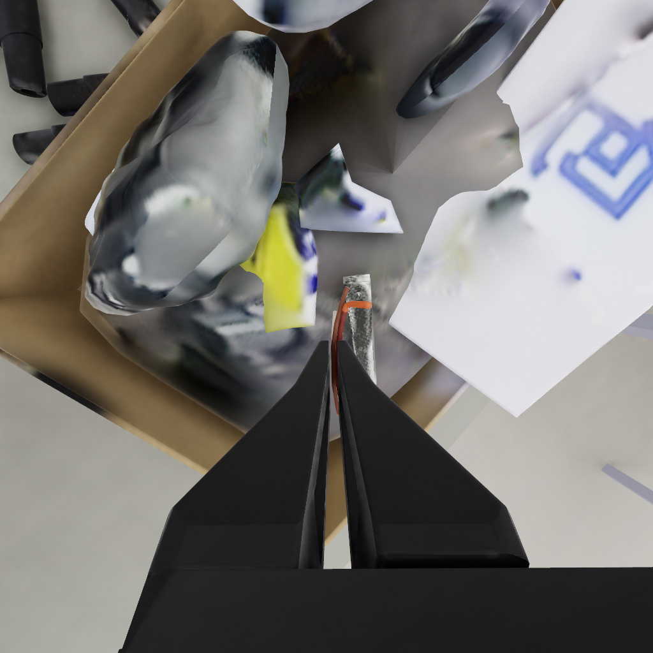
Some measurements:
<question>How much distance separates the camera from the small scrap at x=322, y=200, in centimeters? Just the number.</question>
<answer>13.6</answer>
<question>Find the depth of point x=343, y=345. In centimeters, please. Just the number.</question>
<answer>10.9</answer>
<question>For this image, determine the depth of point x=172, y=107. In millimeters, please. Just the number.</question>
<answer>108</answer>
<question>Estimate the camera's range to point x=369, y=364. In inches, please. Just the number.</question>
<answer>6.1</answer>
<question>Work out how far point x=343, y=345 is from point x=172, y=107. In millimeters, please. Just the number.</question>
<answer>94</answer>
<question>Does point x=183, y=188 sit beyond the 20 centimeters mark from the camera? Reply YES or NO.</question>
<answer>NO</answer>
